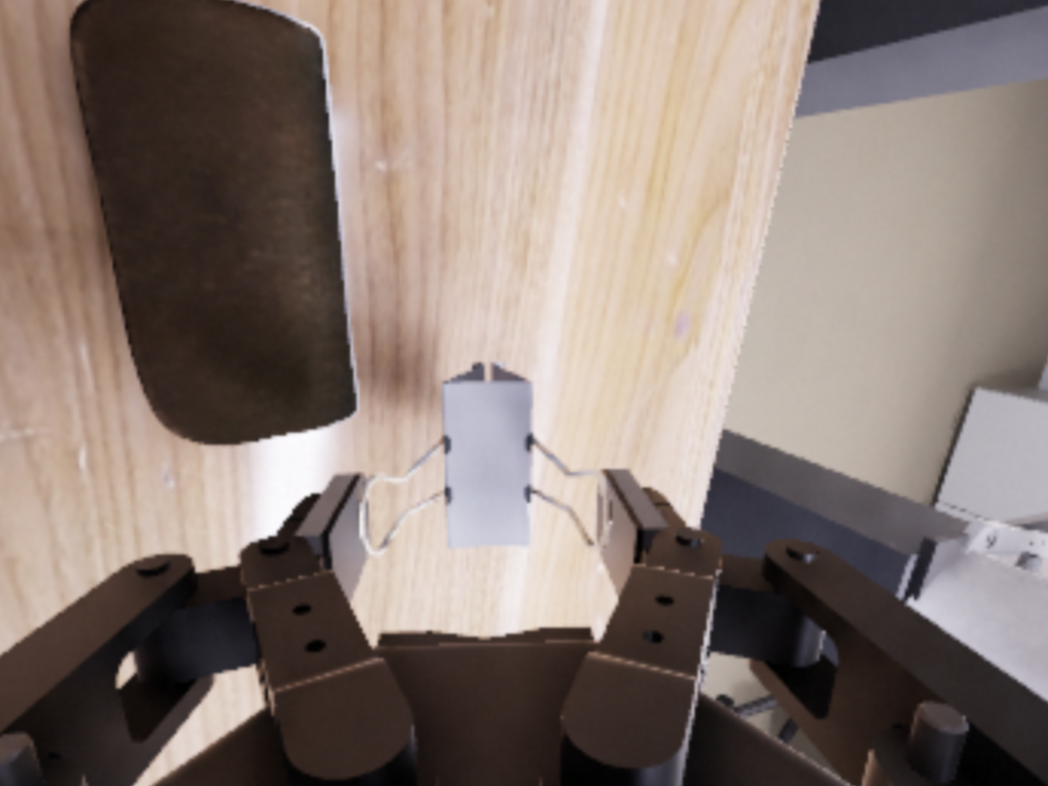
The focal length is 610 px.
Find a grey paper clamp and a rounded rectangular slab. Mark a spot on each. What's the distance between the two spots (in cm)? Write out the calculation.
Grey paper clamp: at (473, 428), depth: about 17.3 cm
Rounded rectangular slab: at (226, 80), depth: about 15.5 cm
Gap across the image: about 10.6 cm
Depth gap = 17.3 - 15.5 = 1.8 cm
Distance = sqrt(gap across the image^2 + depth gap^2) = sqrt(10.6^2 + 1.8^2) = 10.8 cm
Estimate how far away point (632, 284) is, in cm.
26.5
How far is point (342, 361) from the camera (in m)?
0.190
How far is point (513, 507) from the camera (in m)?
0.181
